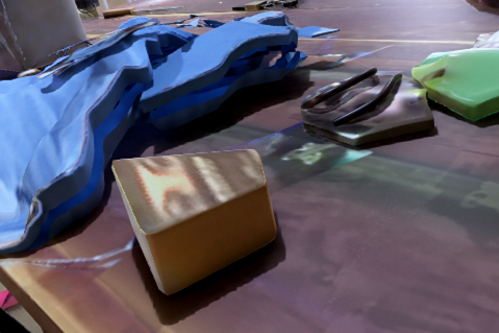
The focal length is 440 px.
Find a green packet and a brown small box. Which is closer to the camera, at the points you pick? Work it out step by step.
Green packet: pixel (479, 90), depth ~ 29.7 cm
Brown small box: pixel (214, 198), depth ~ 20.6 cm
Depths: 20.6 < 29.7
Answer: brown small box
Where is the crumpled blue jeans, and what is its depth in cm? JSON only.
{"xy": [9, 156], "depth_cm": 32.6}
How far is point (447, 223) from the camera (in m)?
0.213
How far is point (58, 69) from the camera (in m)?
0.368
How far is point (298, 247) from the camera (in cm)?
21.8
